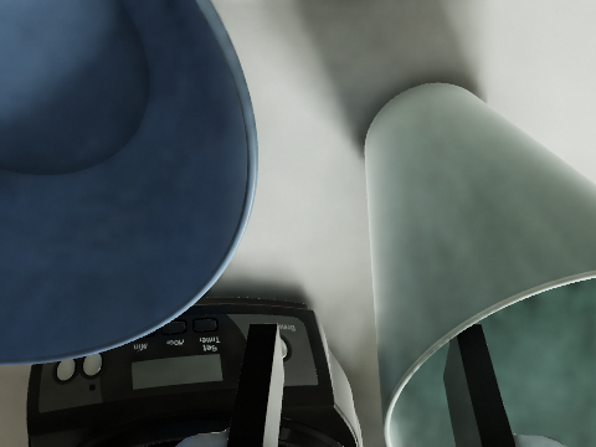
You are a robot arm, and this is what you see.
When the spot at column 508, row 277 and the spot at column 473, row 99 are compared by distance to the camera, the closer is the spot at column 508, row 277.
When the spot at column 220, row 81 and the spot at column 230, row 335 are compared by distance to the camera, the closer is the spot at column 220, row 81.
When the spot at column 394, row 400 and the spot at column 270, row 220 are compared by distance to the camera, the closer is the spot at column 394, row 400.
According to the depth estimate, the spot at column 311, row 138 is 21.8 cm from the camera.
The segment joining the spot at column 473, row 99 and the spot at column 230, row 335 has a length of 15.5 cm.
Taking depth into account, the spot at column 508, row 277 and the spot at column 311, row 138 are 13.1 cm apart.
